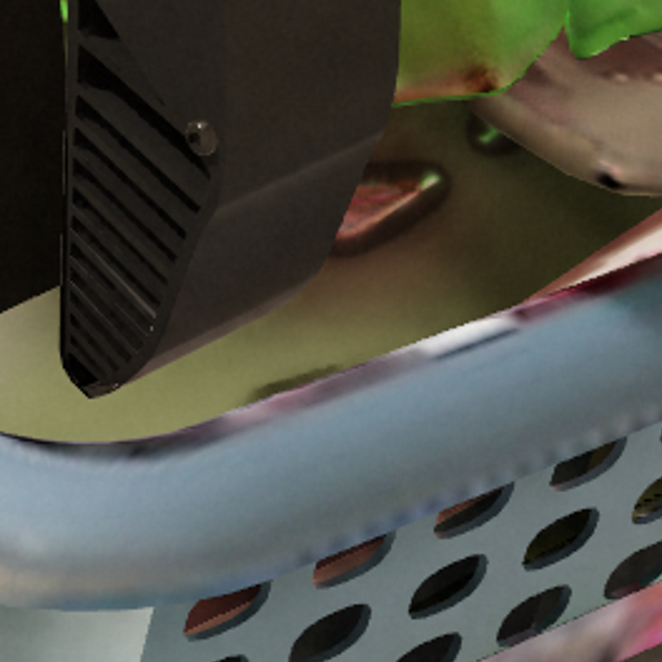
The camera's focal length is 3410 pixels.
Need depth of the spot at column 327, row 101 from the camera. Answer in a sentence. In camera coordinates, the spot at column 327, row 101 has a depth of 35.7 cm.
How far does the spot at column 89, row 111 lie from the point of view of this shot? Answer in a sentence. Measured from the camera, the spot at column 89, row 111 is 36.3 cm away.
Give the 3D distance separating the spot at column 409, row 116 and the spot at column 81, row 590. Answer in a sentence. The spot at column 409, row 116 and the spot at column 81, row 590 are 16.1 cm apart.
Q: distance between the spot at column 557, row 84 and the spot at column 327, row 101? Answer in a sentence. A string stretched from the spot at column 557, row 84 to the spot at column 327, row 101 would measure 11.0 cm.
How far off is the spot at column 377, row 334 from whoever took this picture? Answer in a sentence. The camera is separated from the spot at column 377, row 334 by 44.5 cm.
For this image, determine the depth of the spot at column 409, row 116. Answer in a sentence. The distance between the lens and the spot at column 409, row 116 is 46.9 cm.
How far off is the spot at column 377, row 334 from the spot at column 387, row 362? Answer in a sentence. The spot at column 387, row 362 and the spot at column 377, row 334 sit about 10.1 cm from each other.
